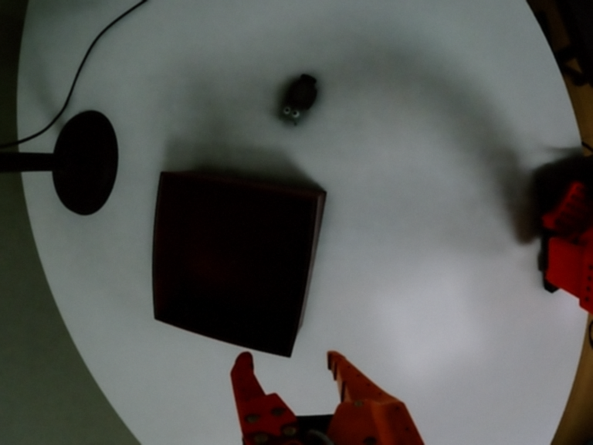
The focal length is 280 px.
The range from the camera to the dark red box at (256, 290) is 23cm.
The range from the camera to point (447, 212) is 21cm.
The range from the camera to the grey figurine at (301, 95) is 20cm.
